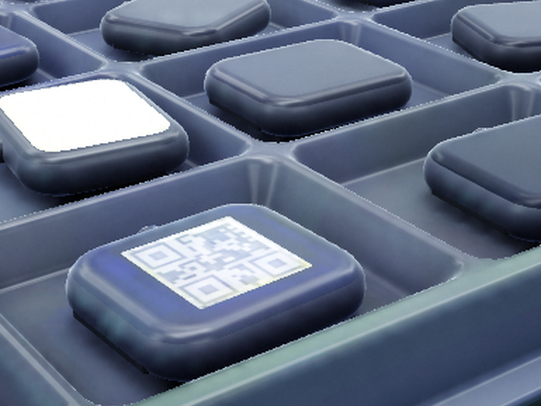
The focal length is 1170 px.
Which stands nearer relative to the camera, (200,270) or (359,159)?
(200,270)

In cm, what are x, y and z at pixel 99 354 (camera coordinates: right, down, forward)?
(-2.8, 2.5, 18.9)

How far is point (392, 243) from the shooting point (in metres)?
0.211

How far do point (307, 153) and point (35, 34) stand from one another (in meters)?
0.107

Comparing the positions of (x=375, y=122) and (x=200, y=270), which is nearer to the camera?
(x=200, y=270)

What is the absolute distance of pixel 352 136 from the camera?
0.826ft

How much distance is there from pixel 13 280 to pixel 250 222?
0.044m

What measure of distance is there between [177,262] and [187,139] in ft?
0.196

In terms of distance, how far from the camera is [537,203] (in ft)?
0.713

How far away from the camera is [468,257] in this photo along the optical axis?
0.657 ft

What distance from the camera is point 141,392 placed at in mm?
179

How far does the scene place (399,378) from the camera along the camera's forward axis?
0.598ft

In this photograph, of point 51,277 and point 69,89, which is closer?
point 51,277

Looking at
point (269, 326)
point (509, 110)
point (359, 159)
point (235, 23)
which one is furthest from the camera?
point (235, 23)

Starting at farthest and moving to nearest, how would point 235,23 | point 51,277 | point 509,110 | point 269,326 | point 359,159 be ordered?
1. point 235,23
2. point 509,110
3. point 359,159
4. point 51,277
5. point 269,326

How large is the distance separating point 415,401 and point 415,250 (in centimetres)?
3.2

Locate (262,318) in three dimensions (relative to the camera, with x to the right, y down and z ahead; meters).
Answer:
(-0.001, 0.018, 0.181)

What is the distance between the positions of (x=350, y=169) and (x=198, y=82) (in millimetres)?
62

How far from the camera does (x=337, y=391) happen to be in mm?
175

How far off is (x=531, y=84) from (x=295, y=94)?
0.057 m

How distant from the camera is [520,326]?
0.197 meters

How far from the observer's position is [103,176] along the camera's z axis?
237 mm

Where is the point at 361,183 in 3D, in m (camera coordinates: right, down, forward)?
(0.019, -0.004, 0.249)
